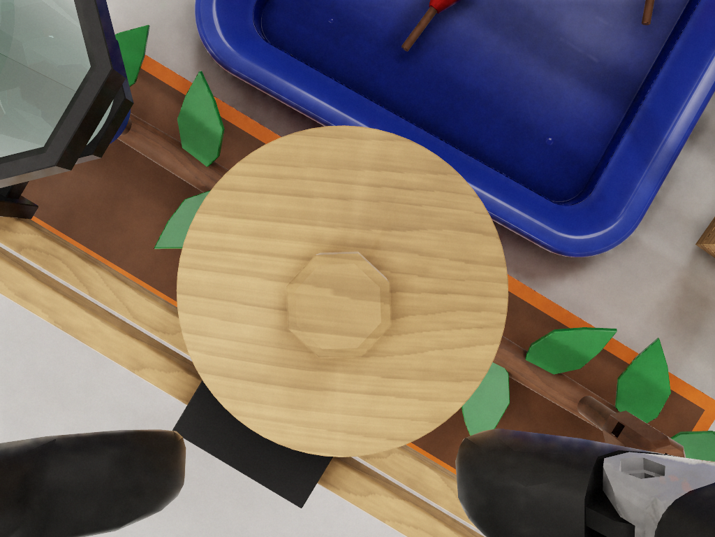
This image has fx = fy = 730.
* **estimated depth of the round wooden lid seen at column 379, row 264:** 12.8 cm
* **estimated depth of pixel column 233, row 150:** 31.1 cm
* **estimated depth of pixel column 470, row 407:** 27.8 cm
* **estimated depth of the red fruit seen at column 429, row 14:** 34.1 cm
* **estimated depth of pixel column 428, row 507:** 18.4 cm
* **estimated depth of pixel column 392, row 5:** 35.1 cm
